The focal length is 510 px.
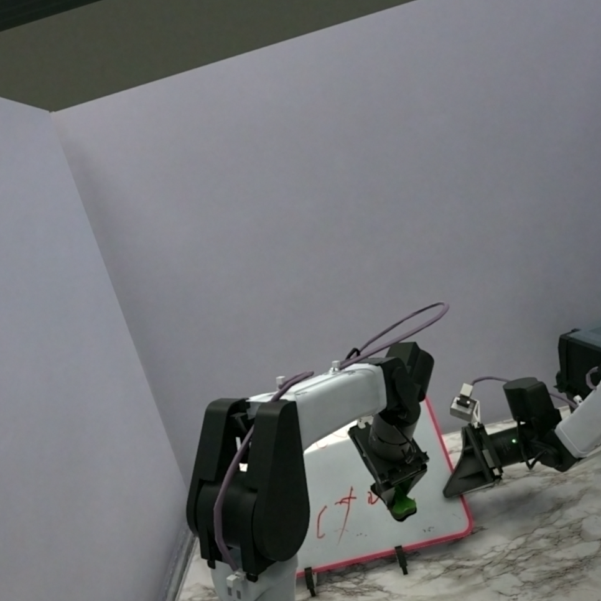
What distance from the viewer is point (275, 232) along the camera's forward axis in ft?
3.689

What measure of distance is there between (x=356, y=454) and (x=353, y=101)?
0.709 metres

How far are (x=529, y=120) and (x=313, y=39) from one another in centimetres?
48.0

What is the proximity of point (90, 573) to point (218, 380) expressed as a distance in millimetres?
486

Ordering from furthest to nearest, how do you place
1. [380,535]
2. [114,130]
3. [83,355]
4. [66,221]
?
[114,130] → [66,221] → [83,355] → [380,535]

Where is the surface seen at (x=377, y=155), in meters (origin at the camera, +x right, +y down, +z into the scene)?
(0.165, -0.309, 1.086)

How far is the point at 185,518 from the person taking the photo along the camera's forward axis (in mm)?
1195

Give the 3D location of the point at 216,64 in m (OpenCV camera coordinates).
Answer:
(-0.176, -0.493, 1.058)

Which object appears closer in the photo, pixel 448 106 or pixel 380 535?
pixel 380 535

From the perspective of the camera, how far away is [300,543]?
430mm

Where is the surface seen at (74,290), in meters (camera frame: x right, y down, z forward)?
(-0.435, -0.020, 0.978)

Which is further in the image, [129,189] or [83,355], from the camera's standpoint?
[129,189]

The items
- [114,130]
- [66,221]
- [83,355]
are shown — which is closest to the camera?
[83,355]

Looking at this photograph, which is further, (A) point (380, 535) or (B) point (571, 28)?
(B) point (571, 28)

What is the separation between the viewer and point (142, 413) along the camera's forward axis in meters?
1.119

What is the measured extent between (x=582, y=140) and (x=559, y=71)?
15.0 centimetres

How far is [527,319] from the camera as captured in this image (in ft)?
3.779

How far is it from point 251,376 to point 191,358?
0.475 feet

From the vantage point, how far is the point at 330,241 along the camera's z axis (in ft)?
3.693

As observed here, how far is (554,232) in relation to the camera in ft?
3.648

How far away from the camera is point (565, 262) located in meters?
1.125

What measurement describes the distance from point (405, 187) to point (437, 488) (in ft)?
1.995

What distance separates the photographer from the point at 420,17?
1.028 meters
